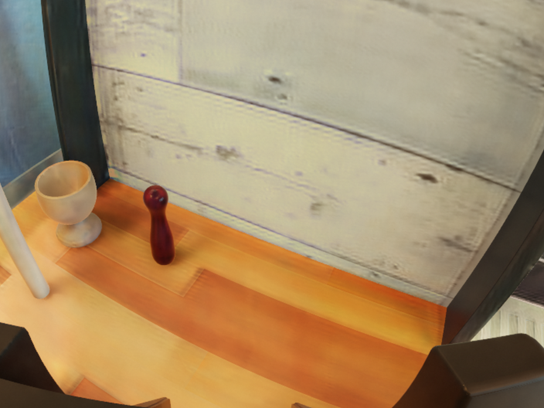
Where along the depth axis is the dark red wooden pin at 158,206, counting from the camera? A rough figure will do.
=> around 24 cm
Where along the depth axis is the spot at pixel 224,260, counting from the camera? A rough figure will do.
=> around 30 cm
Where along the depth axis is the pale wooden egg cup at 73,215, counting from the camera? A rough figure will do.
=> around 26 cm
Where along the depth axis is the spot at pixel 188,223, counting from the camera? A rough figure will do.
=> around 32 cm
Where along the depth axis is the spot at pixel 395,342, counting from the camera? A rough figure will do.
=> around 25 cm
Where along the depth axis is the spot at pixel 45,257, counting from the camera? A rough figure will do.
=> around 27 cm
